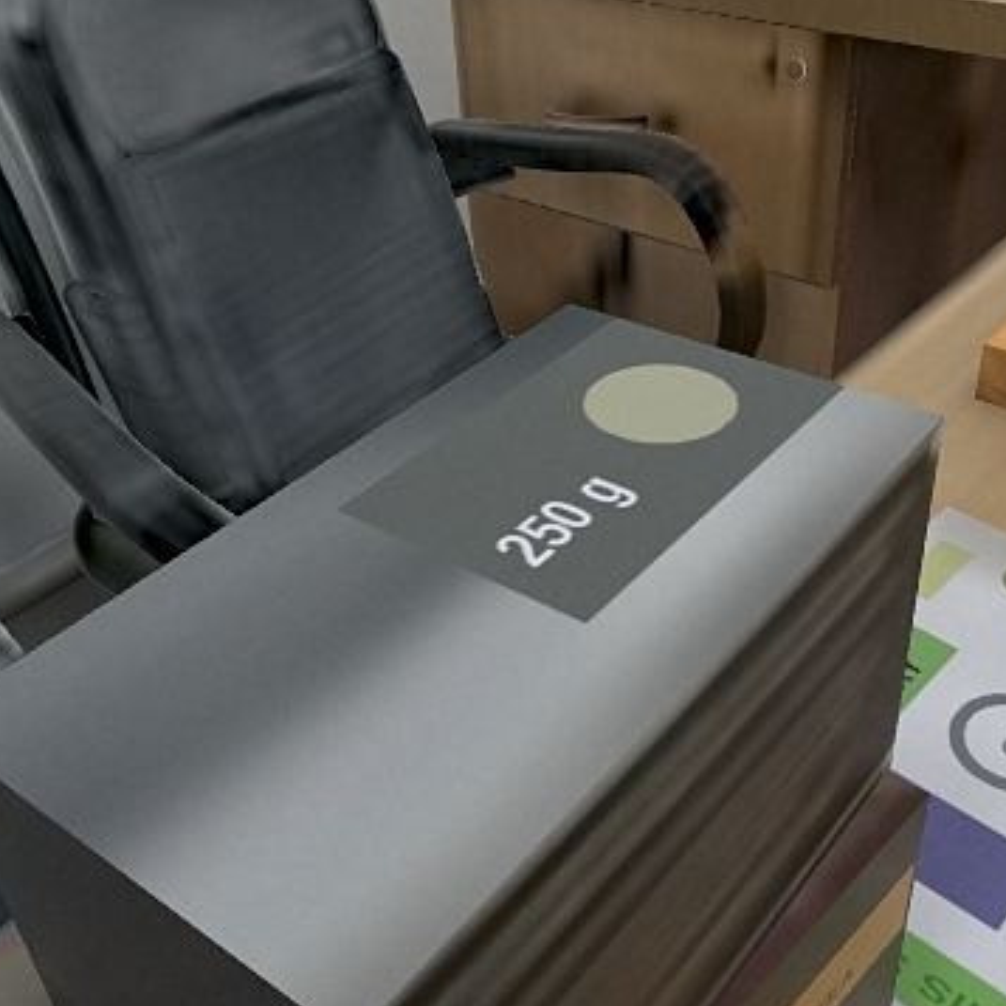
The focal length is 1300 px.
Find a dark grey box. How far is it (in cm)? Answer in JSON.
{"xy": [477, 703], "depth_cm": 15.6}
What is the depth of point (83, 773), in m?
0.15
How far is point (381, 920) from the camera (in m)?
0.13
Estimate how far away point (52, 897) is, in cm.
16.1
